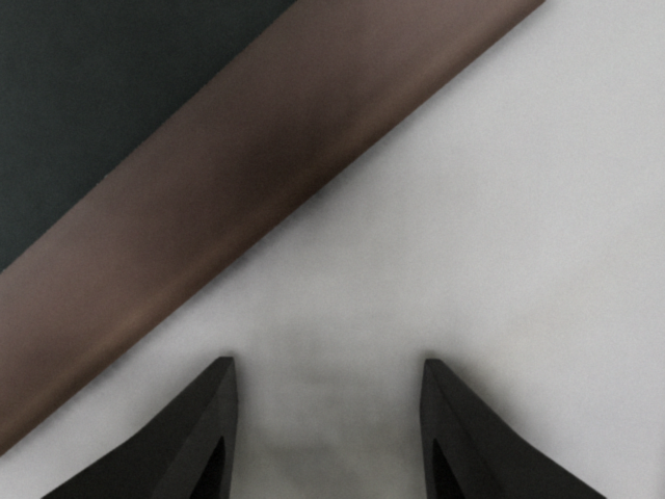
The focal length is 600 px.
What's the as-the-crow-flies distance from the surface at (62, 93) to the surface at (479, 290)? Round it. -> 8 centimetres
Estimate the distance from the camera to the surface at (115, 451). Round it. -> 8 centimetres
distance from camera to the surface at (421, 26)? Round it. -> 9 centimetres
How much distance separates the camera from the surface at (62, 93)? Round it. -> 8 centimetres
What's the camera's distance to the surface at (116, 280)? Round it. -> 10 centimetres
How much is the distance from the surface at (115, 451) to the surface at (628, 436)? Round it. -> 10 centimetres
